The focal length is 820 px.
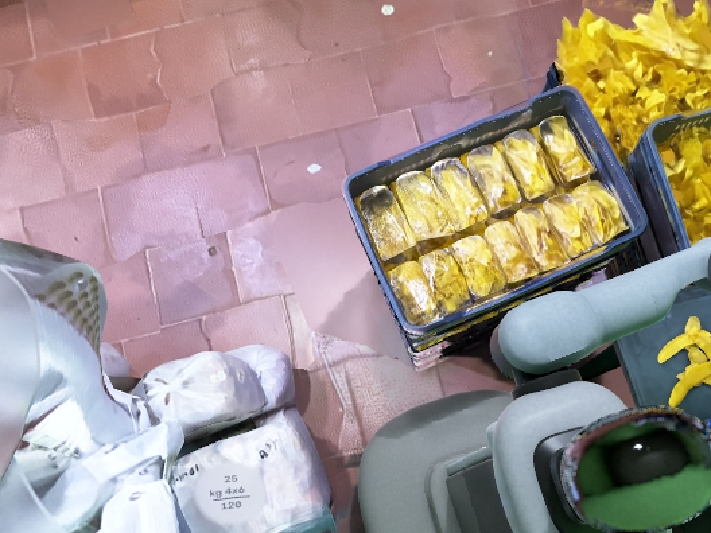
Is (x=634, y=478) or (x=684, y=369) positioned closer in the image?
(x=634, y=478)

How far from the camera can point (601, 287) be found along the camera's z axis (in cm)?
123.6

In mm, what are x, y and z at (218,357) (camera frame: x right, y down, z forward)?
(-353, 235, 2135)

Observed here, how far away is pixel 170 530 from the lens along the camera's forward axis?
1.946 metres

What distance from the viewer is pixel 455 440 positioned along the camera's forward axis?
212.3cm

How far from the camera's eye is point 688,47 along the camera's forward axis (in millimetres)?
2201

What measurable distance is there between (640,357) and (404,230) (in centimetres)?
58.7

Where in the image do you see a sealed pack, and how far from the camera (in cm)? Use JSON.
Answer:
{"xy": [515, 151], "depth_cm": 195.1}

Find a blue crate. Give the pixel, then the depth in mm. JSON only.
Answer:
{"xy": [581, 123], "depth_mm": 1940}

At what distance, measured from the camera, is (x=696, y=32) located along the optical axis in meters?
2.242

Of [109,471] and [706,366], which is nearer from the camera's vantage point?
[706,366]

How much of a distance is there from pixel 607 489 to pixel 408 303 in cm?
103.9

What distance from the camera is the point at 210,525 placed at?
2.058 metres

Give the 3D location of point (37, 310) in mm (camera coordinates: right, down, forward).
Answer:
(-709, 97, 1839)

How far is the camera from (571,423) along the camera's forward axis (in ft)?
3.635

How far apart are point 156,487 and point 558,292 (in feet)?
3.957

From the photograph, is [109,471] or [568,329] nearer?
[568,329]

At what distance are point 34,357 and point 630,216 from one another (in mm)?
1387

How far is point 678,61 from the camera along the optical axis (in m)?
2.206
